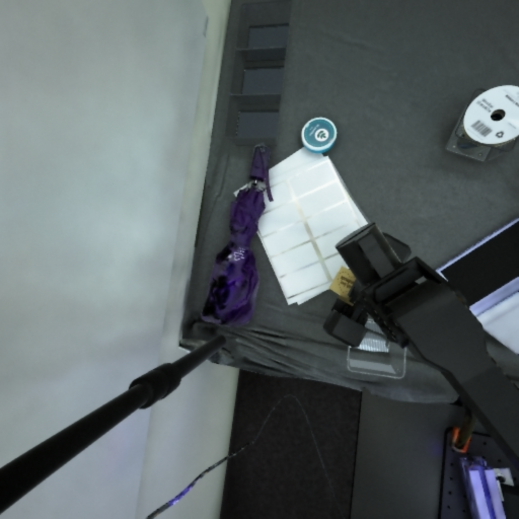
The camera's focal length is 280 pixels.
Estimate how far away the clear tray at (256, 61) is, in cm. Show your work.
Actual size: about 12.7 cm
Edges: (232, 69), (284, 75)
Apparent size = sqrt((284 - 232)^2 + (75 - 69)^2) = 52 px
Depth = focal length * actual size / apparent size = 280 * 12.7 / 52 = 68.4 cm
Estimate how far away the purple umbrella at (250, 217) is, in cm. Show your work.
Actual size: about 40.6 cm
Edges: (224, 325), (267, 147)
Apparent size = sqrt((267 - 224)^2 + (325 - 147)^2) = 183 px
Depth = focal length * actual size / apparent size = 280 * 40.6 / 183 = 62.1 cm
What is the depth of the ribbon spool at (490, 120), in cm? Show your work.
Actual size: about 9.8 cm
Edges: (490, 89), (490, 144)
Apparent size = 144 - 89 = 55 px
Depth = focal length * actual size / apparent size = 280 * 9.8 / 55 = 49.9 cm
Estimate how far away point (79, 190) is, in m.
0.331
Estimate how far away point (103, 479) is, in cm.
43.1
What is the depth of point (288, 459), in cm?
128.9
